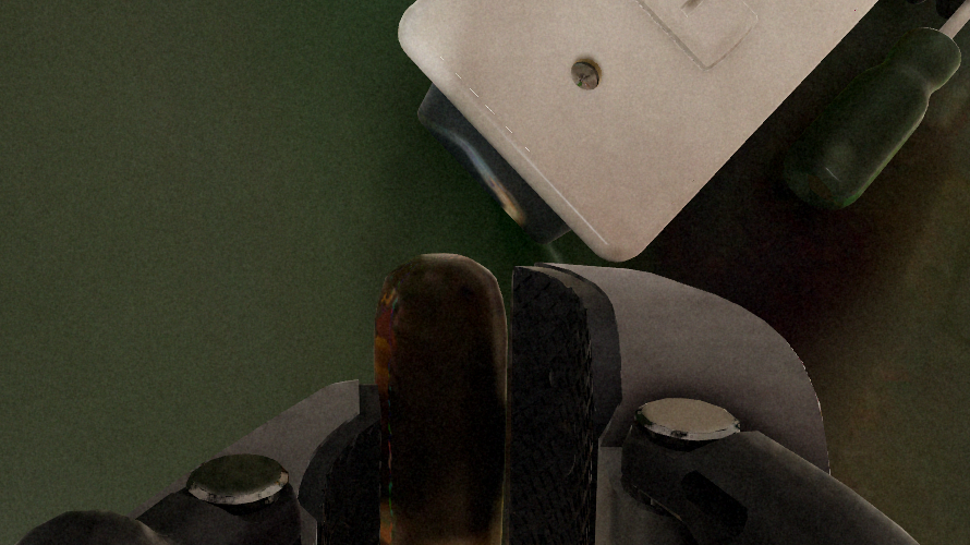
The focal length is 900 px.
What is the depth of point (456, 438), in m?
0.114
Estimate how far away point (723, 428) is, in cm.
6.8
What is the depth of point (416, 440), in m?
0.114
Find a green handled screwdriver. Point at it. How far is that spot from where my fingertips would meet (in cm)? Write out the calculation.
Where the fingertips would meet: at (439, 425), depth ≈ 12.5 cm
Green handled screwdriver: at (838, 166), depth ≈ 24.1 cm
Forward = object depth - fingertip depth = 24.1 - 12.5 = 11.6 cm
Right of the fingertips ≈ 11.1 cm
Down from the fingertips ≈ -3.9 cm
Distance = √(forward² + right² + down²) = √(11.6² + 11.1² + (-3.9)²) = 16.5 cm
